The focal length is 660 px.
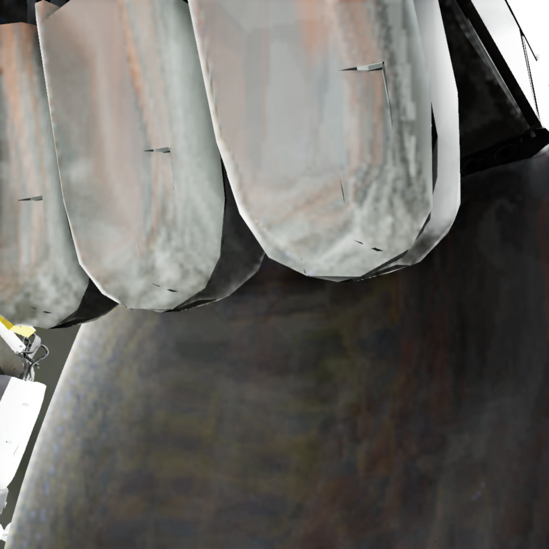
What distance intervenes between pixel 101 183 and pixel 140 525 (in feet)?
0.142

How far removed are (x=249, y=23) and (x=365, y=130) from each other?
0.042ft

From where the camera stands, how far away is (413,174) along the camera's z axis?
43 mm

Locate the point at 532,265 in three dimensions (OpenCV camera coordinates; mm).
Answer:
(27, -1, 68)

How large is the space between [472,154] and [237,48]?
52mm

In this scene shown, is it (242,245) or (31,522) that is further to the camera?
(31,522)

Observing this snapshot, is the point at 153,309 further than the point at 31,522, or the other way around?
the point at 31,522

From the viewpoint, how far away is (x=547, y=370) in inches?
2.40

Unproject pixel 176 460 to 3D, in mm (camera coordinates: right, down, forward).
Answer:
(-12, 23, 82)

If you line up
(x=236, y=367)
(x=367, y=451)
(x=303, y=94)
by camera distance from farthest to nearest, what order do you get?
(x=236, y=367), (x=367, y=451), (x=303, y=94)

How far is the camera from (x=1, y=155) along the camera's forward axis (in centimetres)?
7.0

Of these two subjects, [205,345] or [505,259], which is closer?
[505,259]

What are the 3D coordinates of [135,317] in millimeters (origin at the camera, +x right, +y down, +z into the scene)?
(-22, 7, 105)

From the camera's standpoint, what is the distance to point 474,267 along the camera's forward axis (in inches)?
2.79

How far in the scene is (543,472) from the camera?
0.056 metres

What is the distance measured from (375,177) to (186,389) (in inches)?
2.14

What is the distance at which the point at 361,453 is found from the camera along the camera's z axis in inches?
2.58

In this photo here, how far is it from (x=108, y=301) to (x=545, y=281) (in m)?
0.047

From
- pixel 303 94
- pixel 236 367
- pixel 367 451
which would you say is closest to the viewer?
pixel 303 94

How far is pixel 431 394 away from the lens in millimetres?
65

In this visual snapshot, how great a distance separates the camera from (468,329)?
0.219 feet

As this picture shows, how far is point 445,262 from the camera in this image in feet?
0.241

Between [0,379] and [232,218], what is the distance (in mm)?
495
